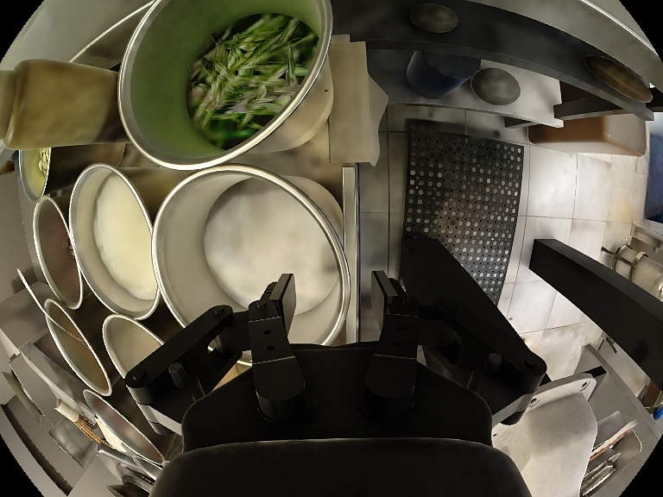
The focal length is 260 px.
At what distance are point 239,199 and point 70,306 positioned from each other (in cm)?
23.8

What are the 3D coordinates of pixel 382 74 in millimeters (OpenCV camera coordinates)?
(126, -426, 536)

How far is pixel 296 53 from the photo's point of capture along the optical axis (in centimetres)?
13.3

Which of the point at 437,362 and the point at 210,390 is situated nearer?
the point at 210,390

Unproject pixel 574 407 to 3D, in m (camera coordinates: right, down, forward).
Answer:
(0.248, 0.162, 0.147)

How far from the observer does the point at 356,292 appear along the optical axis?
187 millimetres

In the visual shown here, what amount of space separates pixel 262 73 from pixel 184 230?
11.5 centimetres

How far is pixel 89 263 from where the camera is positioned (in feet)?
0.534

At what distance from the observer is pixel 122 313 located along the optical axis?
16.1cm

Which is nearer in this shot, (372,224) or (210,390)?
(210,390)

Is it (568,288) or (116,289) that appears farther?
(568,288)

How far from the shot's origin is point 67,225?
14.4 cm

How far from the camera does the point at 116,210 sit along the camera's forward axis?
6.14 inches

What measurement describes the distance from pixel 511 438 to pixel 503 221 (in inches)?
36.80

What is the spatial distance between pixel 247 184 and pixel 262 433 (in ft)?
0.481

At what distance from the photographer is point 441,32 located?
0.726 feet

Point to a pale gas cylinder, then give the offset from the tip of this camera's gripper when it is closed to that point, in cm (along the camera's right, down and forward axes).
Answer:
[615, 259], offset (145.4, 3.1, 62.0)

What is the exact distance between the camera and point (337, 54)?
0.612ft
